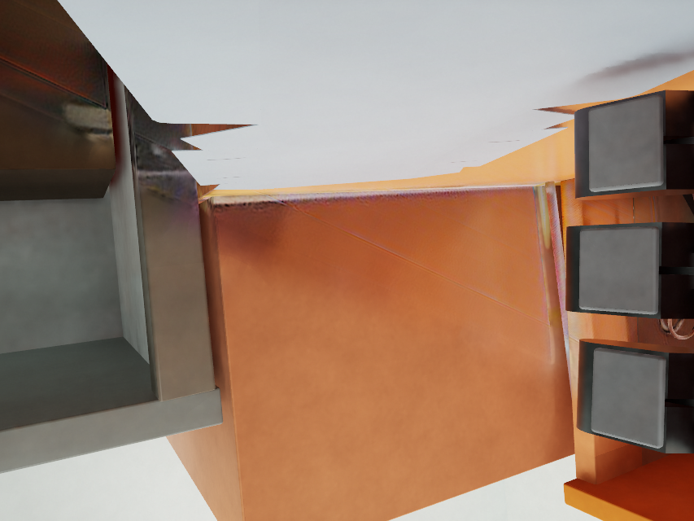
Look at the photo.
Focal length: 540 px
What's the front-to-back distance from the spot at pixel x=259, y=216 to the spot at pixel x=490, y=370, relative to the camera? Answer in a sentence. The spot at pixel x=490, y=370 sits 4.1 inches further back.
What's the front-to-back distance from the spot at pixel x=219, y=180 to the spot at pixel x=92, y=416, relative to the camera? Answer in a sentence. The spot at pixel x=92, y=416 sits 2.1 inches further back.
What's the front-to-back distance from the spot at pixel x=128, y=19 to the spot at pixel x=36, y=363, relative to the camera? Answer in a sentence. The spot at pixel x=36, y=363 sits 20.3 inches further back.
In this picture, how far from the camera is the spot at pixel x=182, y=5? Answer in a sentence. Its depth is about 4.1 inches.
